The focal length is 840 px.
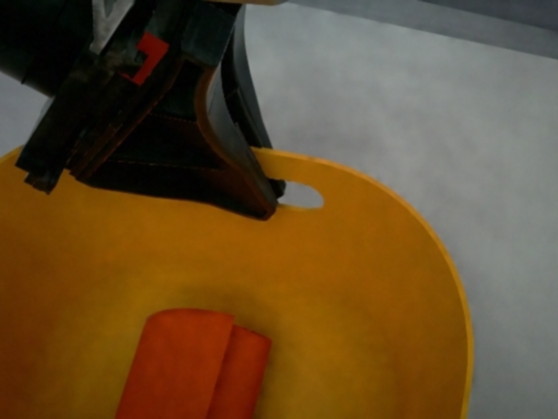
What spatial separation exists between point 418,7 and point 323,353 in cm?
32.2

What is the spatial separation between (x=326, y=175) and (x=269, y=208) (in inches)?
1.17

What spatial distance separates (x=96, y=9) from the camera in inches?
8.88

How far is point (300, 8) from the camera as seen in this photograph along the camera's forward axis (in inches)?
23.68

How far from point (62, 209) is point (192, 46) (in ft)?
0.503

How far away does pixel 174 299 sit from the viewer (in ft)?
1.428

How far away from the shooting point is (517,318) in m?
0.499

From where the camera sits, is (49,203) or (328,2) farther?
(328,2)

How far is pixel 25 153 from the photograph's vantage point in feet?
0.975

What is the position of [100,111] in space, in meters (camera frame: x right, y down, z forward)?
(-0.058, -0.032, 0.276)

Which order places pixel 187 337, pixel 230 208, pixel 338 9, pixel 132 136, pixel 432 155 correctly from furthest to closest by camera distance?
pixel 338 9
pixel 432 155
pixel 187 337
pixel 230 208
pixel 132 136

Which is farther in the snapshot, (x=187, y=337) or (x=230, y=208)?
(x=187, y=337)

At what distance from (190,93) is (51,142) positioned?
0.050 metres

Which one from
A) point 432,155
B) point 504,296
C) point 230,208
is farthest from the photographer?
point 432,155

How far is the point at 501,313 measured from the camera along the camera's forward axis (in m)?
0.501

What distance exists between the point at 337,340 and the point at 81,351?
0.128m

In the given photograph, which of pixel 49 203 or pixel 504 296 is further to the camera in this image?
pixel 504 296

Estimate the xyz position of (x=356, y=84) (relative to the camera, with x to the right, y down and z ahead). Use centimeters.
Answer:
(5.3, -8.5, 57.3)

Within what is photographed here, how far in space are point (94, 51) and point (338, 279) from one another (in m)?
0.193

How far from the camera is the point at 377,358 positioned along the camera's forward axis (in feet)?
1.341

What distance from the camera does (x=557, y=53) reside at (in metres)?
0.614

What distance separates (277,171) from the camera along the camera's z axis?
1.110ft

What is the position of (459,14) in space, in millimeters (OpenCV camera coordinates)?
(136, -148, 632)
